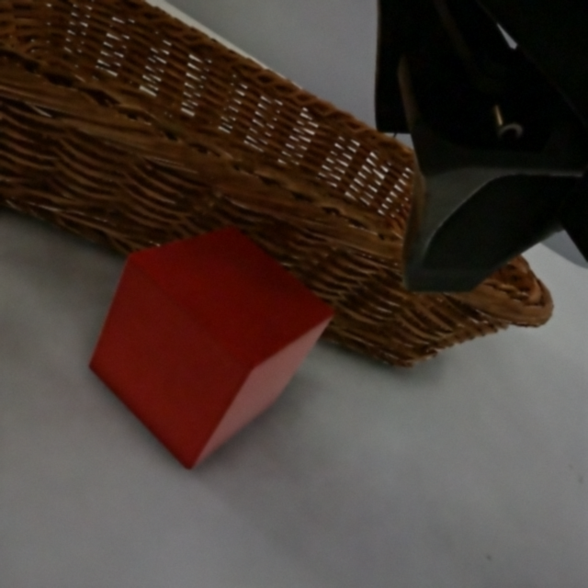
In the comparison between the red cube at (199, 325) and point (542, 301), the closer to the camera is the red cube at (199, 325).
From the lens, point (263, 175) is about 182 millimetres away.
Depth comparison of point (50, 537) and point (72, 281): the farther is point (72, 281).
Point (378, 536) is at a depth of 174 millimetres.
